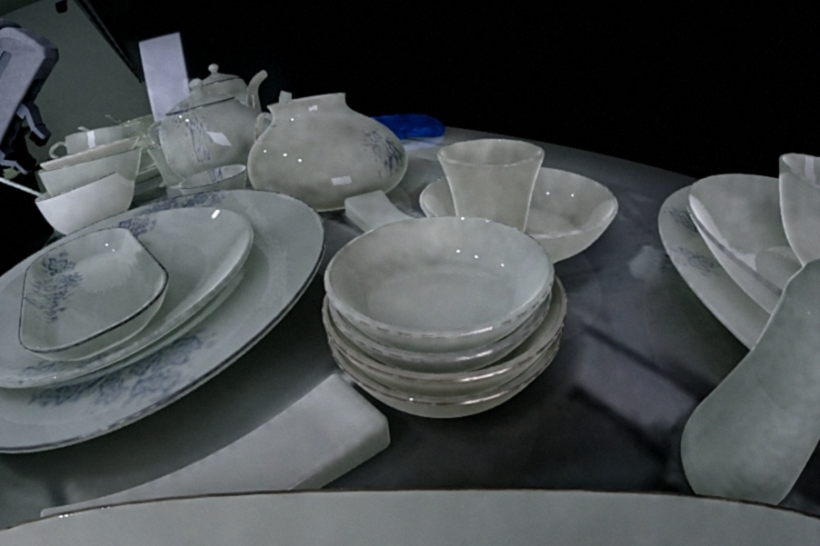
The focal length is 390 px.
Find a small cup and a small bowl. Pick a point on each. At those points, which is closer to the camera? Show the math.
Small cup: pixel (475, 173), depth ≈ 18.0 cm
Small bowl: pixel (428, 291), depth ≈ 13.1 cm
Depths: 13.1 < 18.0
Closer: small bowl
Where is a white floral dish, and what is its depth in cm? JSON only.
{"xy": [94, 278], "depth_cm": 20.6}
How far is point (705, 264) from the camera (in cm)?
13.1
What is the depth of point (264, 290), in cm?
16.8
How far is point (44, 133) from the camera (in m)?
0.303
